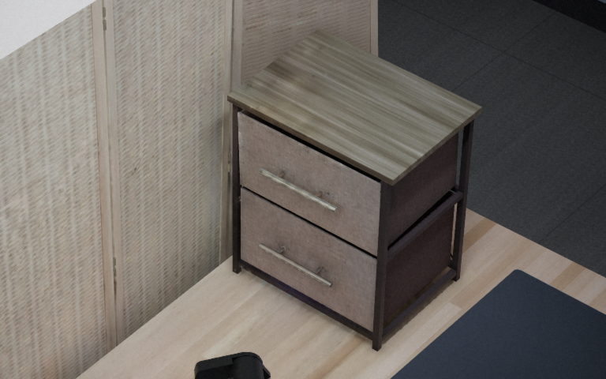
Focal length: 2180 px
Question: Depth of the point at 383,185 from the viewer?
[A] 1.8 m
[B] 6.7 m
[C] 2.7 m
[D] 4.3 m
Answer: D

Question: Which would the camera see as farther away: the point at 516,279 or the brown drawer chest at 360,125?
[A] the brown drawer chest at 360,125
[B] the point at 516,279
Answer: A

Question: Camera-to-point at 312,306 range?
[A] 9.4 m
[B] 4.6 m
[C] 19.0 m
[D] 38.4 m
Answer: B

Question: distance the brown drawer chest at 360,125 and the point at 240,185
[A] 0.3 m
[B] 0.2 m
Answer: A

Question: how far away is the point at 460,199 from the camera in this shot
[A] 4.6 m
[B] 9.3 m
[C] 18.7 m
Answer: A

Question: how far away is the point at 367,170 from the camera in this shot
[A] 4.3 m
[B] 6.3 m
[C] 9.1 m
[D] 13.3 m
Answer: A

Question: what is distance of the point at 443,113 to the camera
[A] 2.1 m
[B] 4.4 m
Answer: B

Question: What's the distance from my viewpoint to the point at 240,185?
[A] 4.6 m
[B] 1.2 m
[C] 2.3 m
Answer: A

